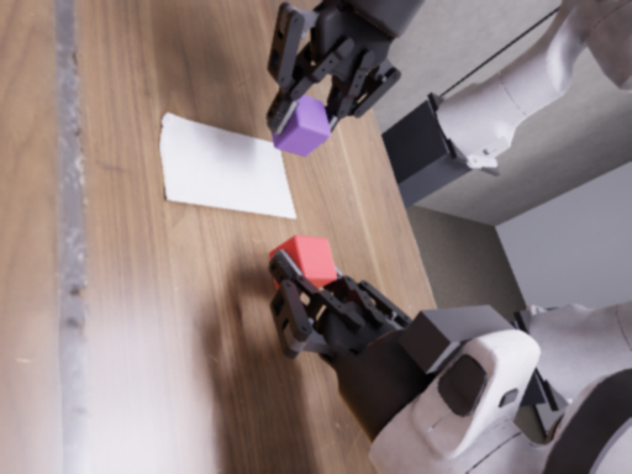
In this photo, does the white paper at pixel (232, 175) lie less than 27 cm from the point the shot was taken from?
A. Yes B. No
-> B
what is distance of point (103, 99) to the camera
A. 78.2 cm B. 38.9 cm
-> B
What's the spatial distance between the white paper at pixel (232, 175) and point (298, 341)?
A. 36.8 cm B. 59.4 cm C. 14.1 cm D. 22.8 cm
-> D
For this photo, is point (605, 346) or point (5, 326) closer to the camera?
A. point (605, 346) B. point (5, 326)
-> B
